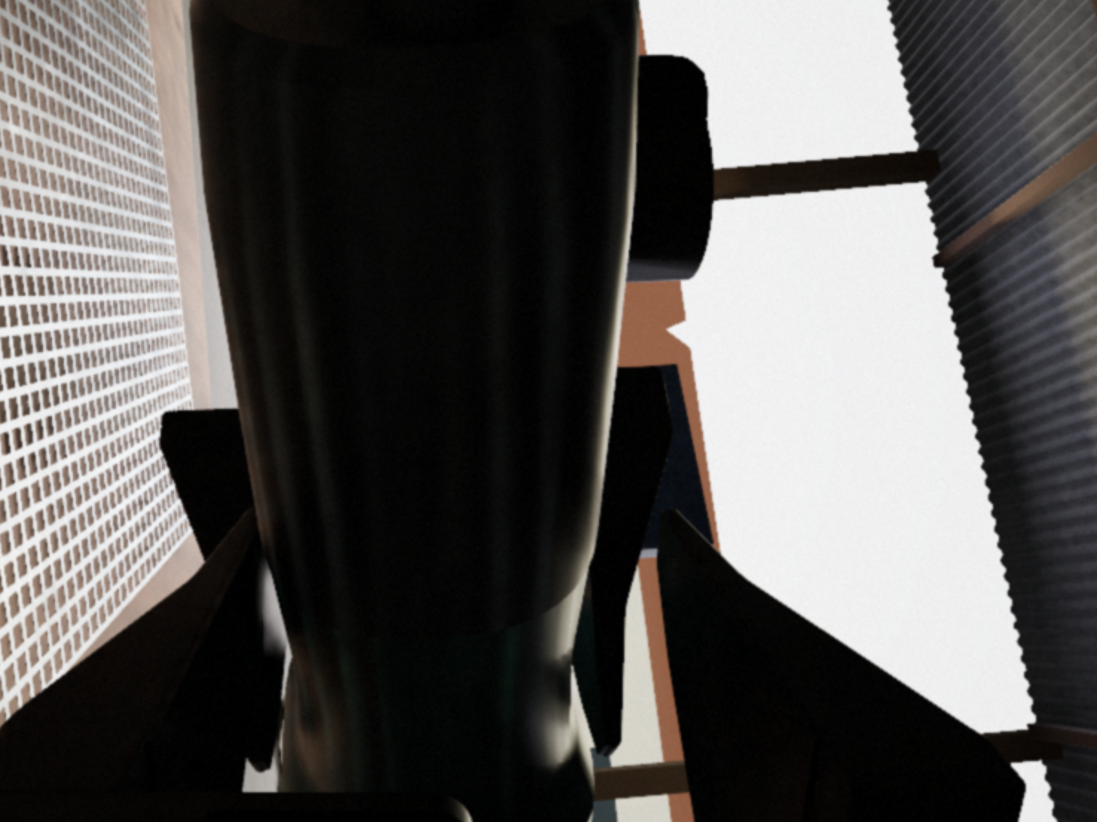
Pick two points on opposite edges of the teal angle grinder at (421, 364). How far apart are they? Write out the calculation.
Real size ≈ 5.0 cm
Endpoints: (231, 364), (616, 364)
Size in pixels = 616 - 231 = 385 px
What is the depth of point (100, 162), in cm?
61.9
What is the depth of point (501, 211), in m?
0.108
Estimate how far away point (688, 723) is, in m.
0.174
